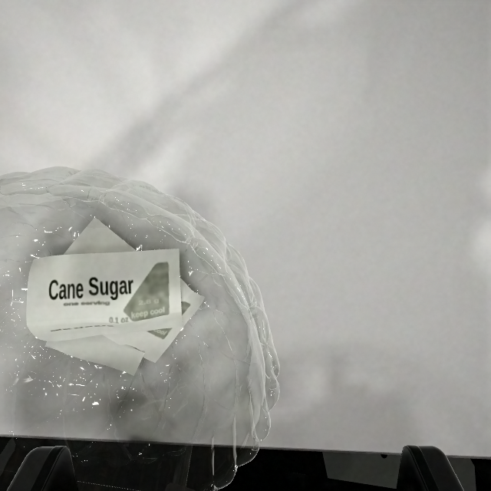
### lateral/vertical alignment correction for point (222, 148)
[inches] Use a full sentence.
To face point (222, 148) head-on, the hand should translate 0.3 inches left and 1.8 inches up.

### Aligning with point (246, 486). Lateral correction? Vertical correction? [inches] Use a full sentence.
For the TCP to aim directly at point (246, 486), the required in-plane correction is 0.1 inches right and 5.4 inches down.

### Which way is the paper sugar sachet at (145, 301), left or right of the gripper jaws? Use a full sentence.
Compared with the jaws, the paper sugar sachet at (145, 301) is off to the left.

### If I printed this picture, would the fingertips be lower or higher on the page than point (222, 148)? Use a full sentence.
In the picture, the fingertips appear lower than point (222, 148).

